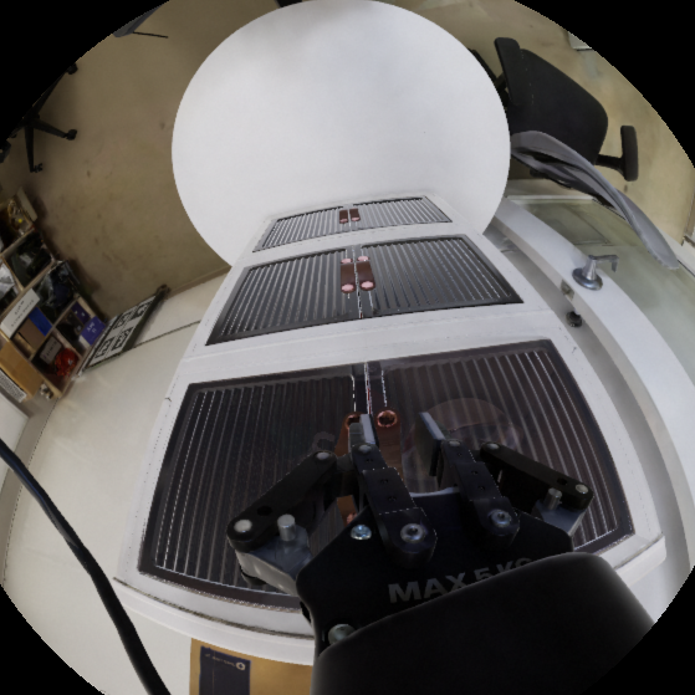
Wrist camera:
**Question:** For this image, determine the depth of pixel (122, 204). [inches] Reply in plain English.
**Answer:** The distance between the camera and pixel (122, 204) comes out to 45.1 in.

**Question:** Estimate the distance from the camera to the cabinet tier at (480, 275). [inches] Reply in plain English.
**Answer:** In camera coordinates, the cabinet tier at (480, 275) has a depth of 13.4 in.

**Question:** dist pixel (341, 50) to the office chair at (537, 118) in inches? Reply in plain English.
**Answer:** The distance separating pixel (341, 50) and the office chair at (537, 118) is roughly 29.1 in.

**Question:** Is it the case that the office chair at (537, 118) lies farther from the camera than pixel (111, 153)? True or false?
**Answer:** False

